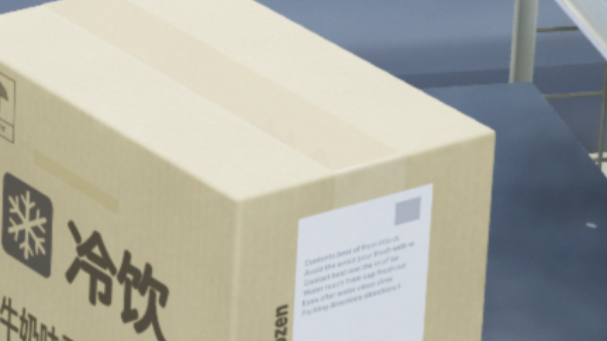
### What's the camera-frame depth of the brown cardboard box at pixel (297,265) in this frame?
284 cm

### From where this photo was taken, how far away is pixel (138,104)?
290 cm

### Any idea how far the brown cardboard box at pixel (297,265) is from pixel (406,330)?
10 cm

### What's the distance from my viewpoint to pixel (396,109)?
292 cm

